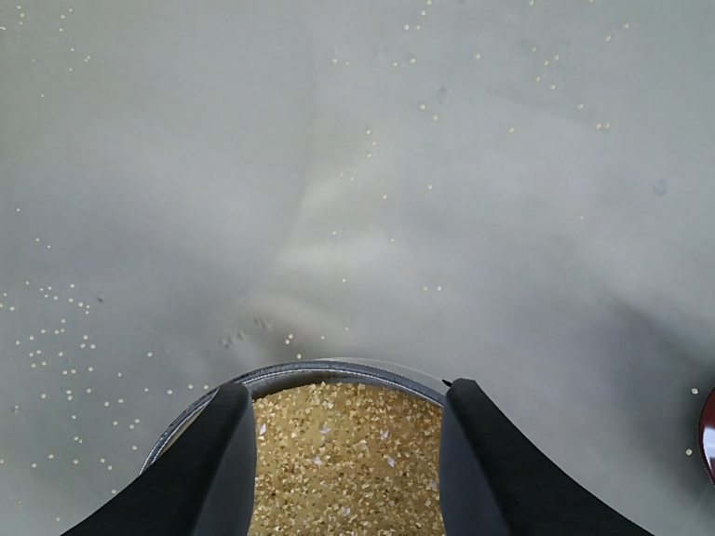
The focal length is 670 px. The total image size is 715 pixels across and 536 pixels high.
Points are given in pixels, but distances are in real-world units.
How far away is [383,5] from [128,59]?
11.0cm

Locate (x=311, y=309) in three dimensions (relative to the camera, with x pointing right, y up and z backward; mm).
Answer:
(-17, -15, -248)

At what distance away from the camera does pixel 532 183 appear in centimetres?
21.9

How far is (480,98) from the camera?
224 millimetres

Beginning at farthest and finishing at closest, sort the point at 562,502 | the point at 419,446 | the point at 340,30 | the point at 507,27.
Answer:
1. the point at 340,30
2. the point at 507,27
3. the point at 419,446
4. the point at 562,502

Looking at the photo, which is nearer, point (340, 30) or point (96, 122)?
point (340, 30)

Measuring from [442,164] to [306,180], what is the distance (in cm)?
5.1

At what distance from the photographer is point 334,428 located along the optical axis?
0.654 feet

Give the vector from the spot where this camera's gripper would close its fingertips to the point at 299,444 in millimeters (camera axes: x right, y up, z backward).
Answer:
(-16, -23, -76)

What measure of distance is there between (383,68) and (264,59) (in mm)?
47

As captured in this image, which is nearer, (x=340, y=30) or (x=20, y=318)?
(x=340, y=30)

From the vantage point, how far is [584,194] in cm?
21.4

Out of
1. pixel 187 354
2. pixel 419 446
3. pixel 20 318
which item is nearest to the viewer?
pixel 419 446

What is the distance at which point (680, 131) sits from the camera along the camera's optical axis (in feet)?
0.669

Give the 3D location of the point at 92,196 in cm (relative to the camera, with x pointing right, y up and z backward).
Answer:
(-11.2, 3.0, -28.2)

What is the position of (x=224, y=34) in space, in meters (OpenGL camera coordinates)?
(-0.051, 0.090, -0.257)

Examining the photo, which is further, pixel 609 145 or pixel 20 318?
pixel 20 318

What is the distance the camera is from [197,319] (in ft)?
0.872

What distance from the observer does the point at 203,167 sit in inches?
10.34

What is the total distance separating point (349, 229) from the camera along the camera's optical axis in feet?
0.794

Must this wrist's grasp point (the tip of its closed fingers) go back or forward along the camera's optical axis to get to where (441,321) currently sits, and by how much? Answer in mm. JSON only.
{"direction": "forward", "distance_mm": 107}

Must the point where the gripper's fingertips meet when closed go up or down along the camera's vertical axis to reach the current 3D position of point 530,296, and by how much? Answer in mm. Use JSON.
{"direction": "up", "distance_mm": 21}

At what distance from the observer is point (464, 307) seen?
9.00 inches

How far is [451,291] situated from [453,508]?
124mm

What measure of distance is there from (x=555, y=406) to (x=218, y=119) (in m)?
0.162

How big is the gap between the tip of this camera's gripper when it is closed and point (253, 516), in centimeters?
10.0

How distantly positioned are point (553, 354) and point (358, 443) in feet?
0.233
